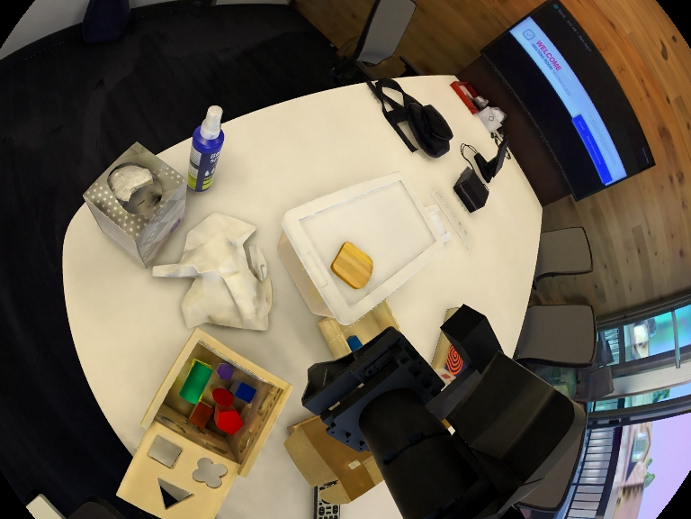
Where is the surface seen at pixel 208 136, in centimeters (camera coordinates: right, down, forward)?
(-19.9, -17.8, 34.3)

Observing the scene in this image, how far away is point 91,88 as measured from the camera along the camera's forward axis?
0.915 meters

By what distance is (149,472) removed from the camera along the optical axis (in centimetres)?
19.7

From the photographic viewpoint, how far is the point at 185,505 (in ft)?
0.660

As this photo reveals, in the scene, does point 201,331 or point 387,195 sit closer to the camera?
point 201,331

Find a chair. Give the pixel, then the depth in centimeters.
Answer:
(376,31), 106.7 centimeters

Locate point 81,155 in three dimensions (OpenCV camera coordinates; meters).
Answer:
(-1.302, -0.512, 0.862)

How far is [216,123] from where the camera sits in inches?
13.00

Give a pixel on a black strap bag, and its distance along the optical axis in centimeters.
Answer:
(424, 118), 91.8 centimeters

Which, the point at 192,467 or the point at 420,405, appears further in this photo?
the point at 192,467

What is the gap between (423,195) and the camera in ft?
2.726

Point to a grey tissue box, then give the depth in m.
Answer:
[134, 203], 0.331 m

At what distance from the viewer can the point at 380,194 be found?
55.0 centimetres

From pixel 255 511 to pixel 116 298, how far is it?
43.5cm

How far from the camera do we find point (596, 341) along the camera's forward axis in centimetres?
92.7

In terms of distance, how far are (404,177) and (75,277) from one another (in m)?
0.683

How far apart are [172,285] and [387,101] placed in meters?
0.909

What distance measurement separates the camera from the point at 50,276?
2.281 ft

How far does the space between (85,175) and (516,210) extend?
7.307 ft

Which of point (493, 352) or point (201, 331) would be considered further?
point (201, 331)

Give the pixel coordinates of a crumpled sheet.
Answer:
(238, 297)
